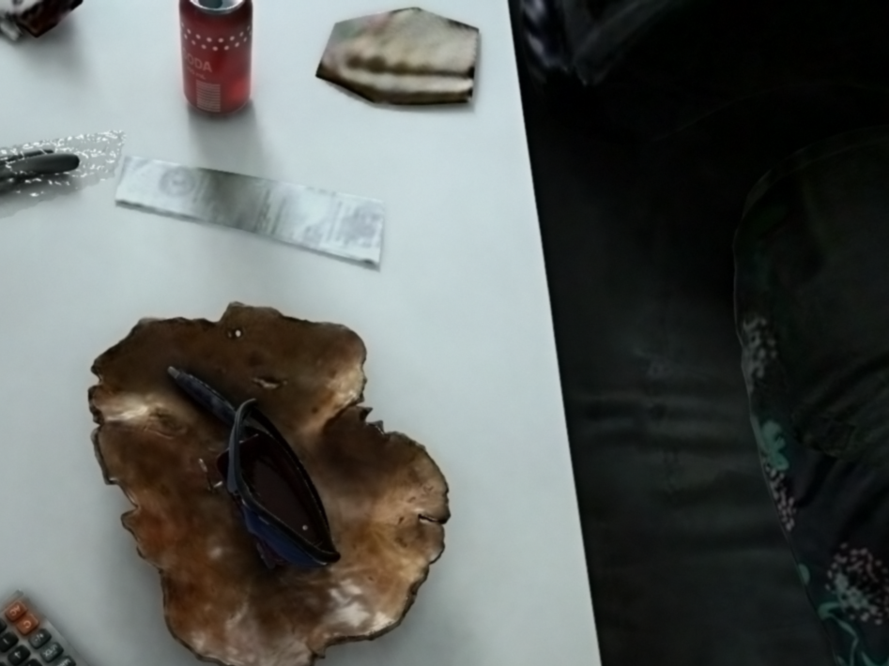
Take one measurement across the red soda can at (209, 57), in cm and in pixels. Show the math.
True size ≈ 6.5 cm
Endpoints: (181, 57), (251, 57)
Apparent size = 251 - 181 = 70 px
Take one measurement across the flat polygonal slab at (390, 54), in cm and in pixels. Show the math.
True size ≈ 15.4 cm
Endpoints: (324, 48), (474, 63)
Apparent size = sqrt((474 - 324)^2 + (63 - 48)^2) = 151 px
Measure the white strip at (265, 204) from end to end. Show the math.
True size ≈ 24.9 cm
Endpoints: (122, 170), (382, 233)
Apparent size = sqrt((382 - 122)^2 + (233 - 170)^2) = 268 px
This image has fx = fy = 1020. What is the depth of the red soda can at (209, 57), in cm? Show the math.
Depth = focal length * true size / apparent size = 1020 * 6.5 / 70 = 94.7 cm
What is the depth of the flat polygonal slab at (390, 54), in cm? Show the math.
Depth = focal length * true size / apparent size = 1020 * 15.4 / 151 = 104.0 cm
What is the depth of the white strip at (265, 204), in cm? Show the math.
Depth = focal length * true size / apparent size = 1020 * 24.9 / 268 = 94.8 cm
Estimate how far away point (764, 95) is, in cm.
137.5
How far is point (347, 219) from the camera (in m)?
0.94
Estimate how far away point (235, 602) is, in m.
0.74
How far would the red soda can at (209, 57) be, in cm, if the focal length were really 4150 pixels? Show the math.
Depth = focal length * true size / apparent size = 4150 * 6.5 / 70 = 385.4 cm
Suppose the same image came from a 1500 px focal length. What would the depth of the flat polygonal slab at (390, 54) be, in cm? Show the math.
Depth = focal length * true size / apparent size = 1500 * 15.4 / 151 = 153.0 cm
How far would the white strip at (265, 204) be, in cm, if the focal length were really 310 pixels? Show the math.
Depth = focal length * true size / apparent size = 310 * 24.9 / 268 = 28.8 cm
